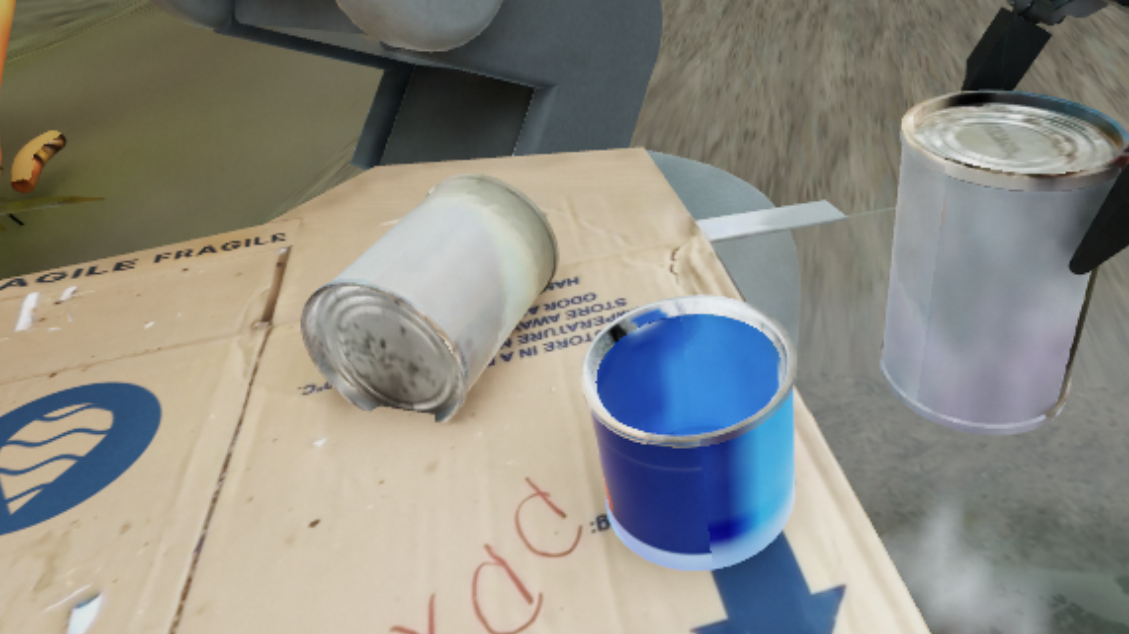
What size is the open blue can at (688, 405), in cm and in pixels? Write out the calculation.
True size ≈ 9.0 cm
Opposite edges: (688, 296), (688, 570)
Apparent size = 570 - 296 = 274 px
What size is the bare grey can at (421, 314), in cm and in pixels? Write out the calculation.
True size ≈ 11.8 cm
Opposite edges: (342, 395), (533, 203)
Apparent size = sqrt((533 - 342)^2 + (395 - 203)^2) = 271 px
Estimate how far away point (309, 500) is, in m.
0.309
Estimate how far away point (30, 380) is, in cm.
39.1
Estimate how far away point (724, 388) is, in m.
0.306
